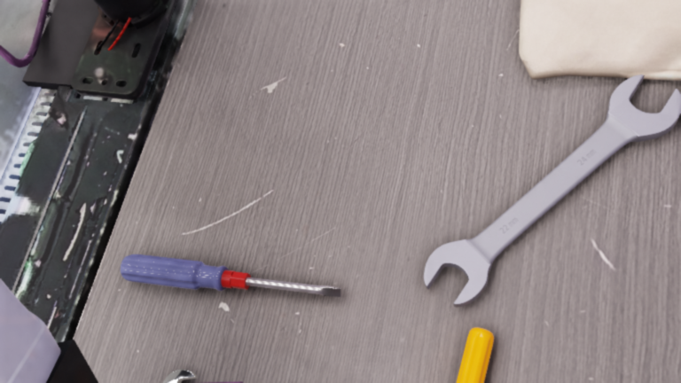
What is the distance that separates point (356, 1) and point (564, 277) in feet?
0.973

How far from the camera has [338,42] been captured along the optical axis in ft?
1.898

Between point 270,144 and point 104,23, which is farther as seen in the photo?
point 104,23

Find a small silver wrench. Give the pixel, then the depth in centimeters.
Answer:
(173,376), 48.6 centimeters

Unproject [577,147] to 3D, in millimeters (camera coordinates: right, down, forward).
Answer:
(174, -32, 493)

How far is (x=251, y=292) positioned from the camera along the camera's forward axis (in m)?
0.505

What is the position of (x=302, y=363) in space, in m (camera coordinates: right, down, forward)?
(-0.027, 0.121, 0.475)

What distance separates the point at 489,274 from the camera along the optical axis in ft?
1.543

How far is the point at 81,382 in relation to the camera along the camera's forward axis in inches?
13.44

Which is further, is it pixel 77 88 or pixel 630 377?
pixel 77 88

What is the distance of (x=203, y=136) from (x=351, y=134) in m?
0.129

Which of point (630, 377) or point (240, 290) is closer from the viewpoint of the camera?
point (630, 377)

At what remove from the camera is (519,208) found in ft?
1.562

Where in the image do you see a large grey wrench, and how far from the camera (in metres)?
[549,191], 0.476 metres

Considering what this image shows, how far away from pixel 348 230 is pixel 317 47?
173mm

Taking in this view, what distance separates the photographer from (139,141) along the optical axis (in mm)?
592

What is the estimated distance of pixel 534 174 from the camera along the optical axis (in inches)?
19.37

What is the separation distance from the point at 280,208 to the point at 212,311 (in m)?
0.094

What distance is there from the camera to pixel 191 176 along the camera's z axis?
558 mm
